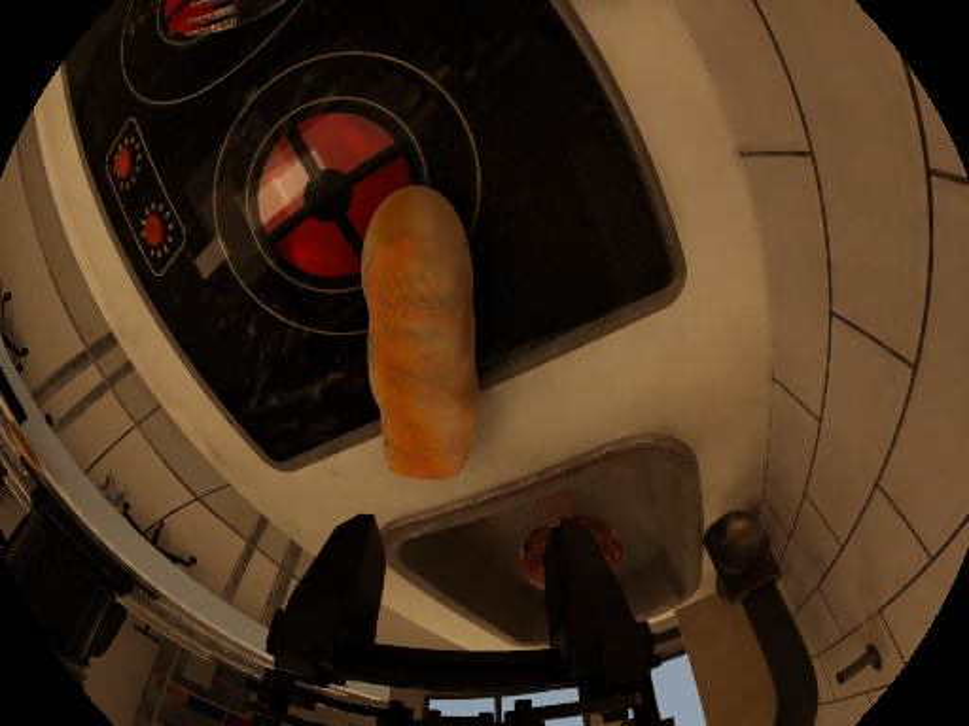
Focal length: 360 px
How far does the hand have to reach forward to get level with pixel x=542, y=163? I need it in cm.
4.1 cm along the approach axis.
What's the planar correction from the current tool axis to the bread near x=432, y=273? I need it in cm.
Go 0.5 cm left and 7.7 cm up.
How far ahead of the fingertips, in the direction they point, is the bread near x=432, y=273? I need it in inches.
0.7 in more.
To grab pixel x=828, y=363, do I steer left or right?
Pixel x=828, y=363? right.
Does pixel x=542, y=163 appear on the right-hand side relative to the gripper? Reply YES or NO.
YES
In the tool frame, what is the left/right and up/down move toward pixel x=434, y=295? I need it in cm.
Move the gripper 0.5 cm left and 7.2 cm up.
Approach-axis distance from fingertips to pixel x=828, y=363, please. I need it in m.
0.009 m ahead.
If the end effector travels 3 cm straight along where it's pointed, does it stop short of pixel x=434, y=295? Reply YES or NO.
NO
